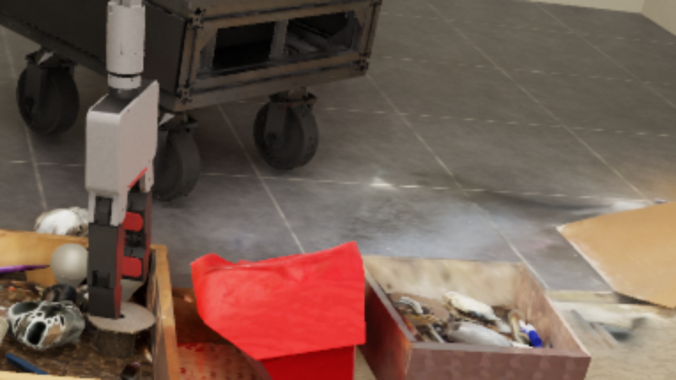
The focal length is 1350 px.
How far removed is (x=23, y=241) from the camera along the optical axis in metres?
2.006

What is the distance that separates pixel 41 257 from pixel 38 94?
58.9 cm

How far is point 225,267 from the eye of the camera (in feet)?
6.465

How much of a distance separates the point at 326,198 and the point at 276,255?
0.299m

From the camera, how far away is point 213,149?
2.693 m

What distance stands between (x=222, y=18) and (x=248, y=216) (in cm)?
38.3

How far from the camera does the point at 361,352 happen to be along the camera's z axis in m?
2.076

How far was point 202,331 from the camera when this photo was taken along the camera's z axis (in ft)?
6.709

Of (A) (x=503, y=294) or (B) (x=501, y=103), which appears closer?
(A) (x=503, y=294)

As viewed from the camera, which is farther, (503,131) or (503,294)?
(503,131)

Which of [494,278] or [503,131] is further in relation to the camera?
[503,131]

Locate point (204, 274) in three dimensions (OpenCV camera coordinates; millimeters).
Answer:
(-196, 124, 1970)

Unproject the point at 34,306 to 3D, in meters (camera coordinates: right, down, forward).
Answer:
(-0.420, 0.161, 1.853)

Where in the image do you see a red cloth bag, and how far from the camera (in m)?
[266, 308], 1.873 m

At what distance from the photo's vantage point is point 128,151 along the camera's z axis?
176.6cm

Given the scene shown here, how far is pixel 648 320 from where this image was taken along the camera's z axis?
7.838 ft

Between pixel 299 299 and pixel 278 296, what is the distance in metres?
0.033

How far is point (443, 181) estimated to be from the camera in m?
2.773
